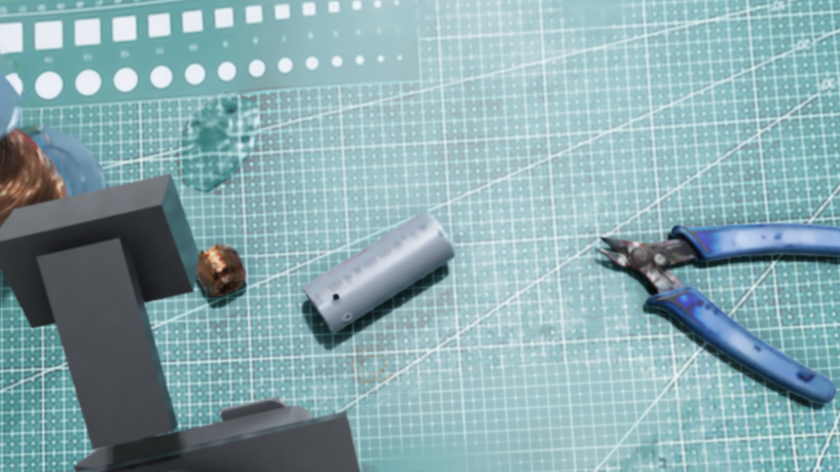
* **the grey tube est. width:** 2.5 cm
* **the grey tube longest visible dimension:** 6.7 cm
